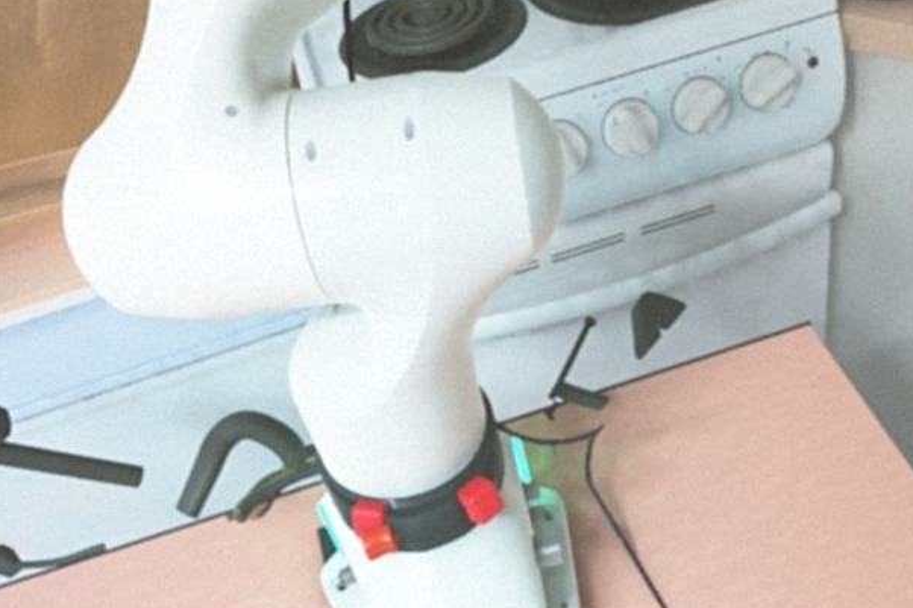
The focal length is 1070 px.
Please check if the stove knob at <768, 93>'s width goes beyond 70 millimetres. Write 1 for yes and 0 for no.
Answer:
0
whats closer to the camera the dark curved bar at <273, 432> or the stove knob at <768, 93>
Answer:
dark curved bar
